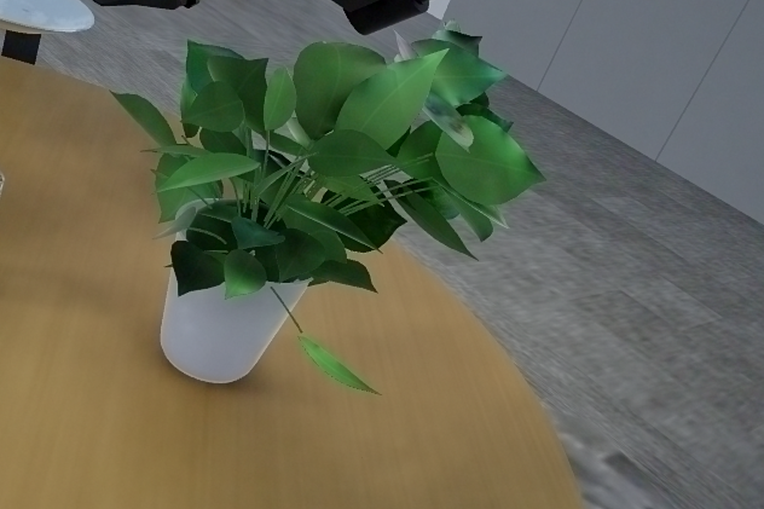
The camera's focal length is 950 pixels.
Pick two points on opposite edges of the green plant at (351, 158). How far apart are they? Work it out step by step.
Real span ≈ 24.8 cm
Edges: (171, 224), (489, 108)
Span in pixels = √((489 − 171)² + (224 − 108)²) = 338 px
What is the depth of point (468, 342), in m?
0.921
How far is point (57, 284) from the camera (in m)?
0.753
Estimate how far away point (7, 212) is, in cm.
82.2
